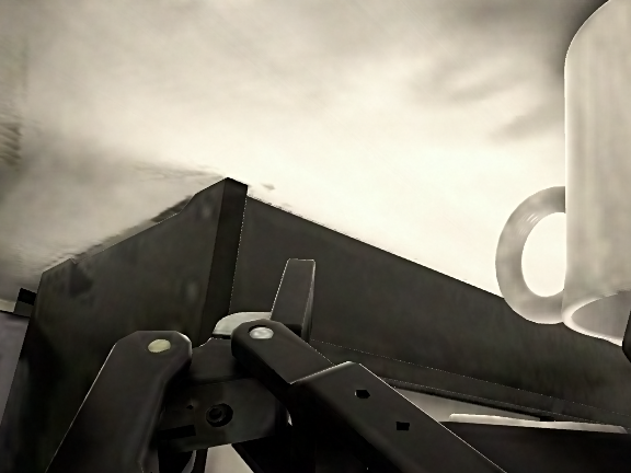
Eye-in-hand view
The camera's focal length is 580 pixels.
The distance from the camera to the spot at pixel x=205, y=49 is 193 millimetres.
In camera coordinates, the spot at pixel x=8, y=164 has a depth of 297 millimetres.
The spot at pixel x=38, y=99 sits 234 millimetres from the camera.
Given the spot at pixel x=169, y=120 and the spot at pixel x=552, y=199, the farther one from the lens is the spot at pixel x=169, y=120.
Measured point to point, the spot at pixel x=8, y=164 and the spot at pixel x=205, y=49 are 158 millimetres apart.
